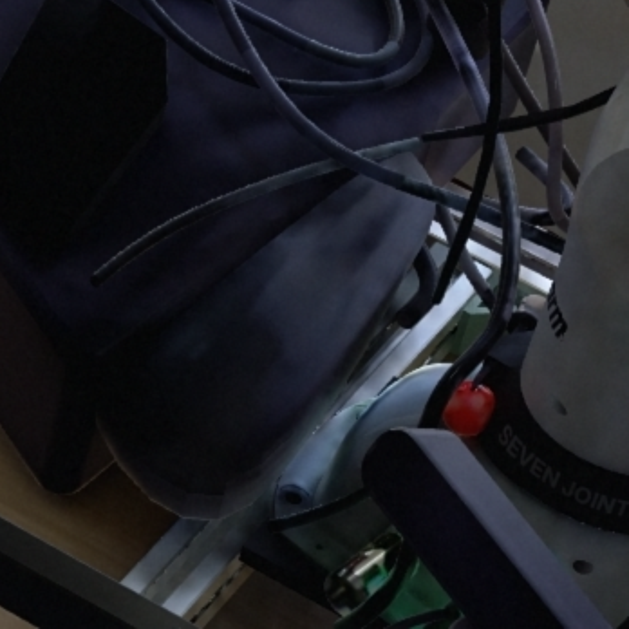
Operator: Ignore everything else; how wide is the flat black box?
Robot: 0.09 metres, roughly.
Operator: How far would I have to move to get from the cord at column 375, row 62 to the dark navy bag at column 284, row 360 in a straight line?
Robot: I get 0.25 metres.
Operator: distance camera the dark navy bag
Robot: The dark navy bag sits about 2.36 metres away.
